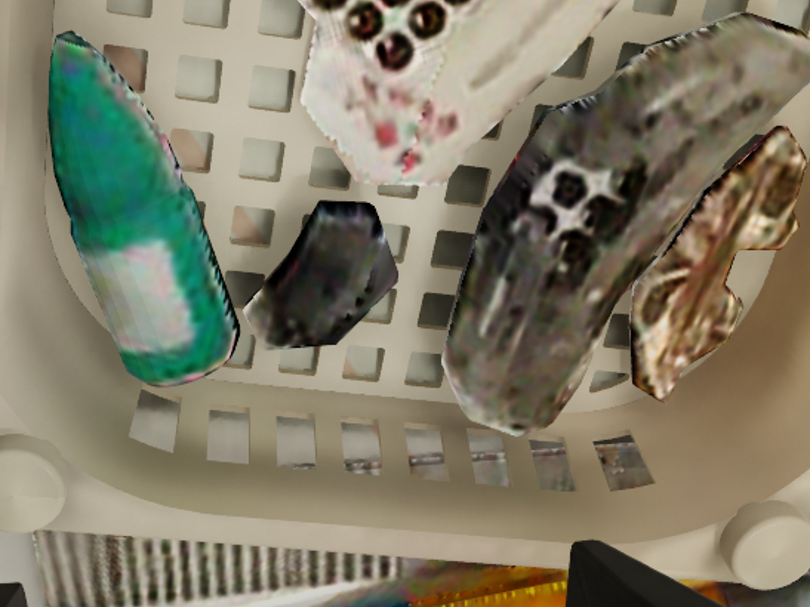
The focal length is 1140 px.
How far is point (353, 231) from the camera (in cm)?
21.8
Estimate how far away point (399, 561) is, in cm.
27.4
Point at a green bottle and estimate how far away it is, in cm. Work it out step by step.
Position in the image: (175, 324)
Opposite edges: (132, 214), (192, 381)
Span in pixels = √((192 − 132)² + (381 − 214)²) = 177 px
Actual span ≈ 3.5 cm
Distance from the camera = focal length × actual span / span in pixels = 1140 × 3.5 / 177 = 22.5 cm
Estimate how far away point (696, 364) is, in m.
0.257
